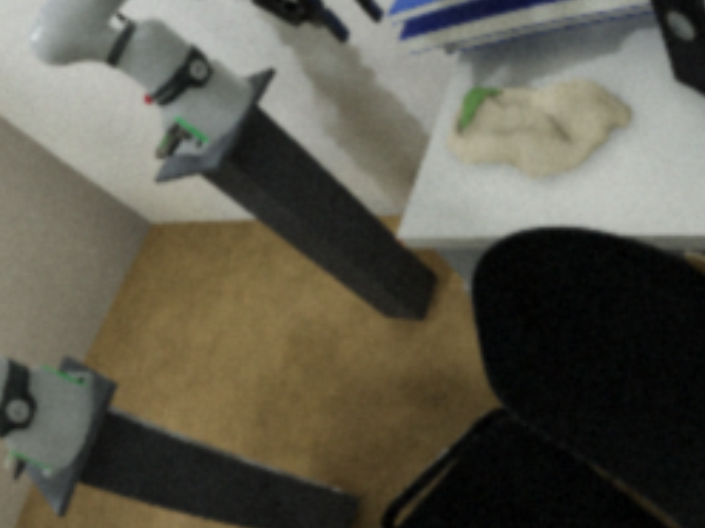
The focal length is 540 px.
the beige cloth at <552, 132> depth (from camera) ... 48.9 cm
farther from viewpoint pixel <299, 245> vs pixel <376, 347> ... pixel <376, 347>
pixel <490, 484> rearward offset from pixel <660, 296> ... 28.9 cm
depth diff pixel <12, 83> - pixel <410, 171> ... 37.4 cm
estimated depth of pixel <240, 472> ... 96.6 cm
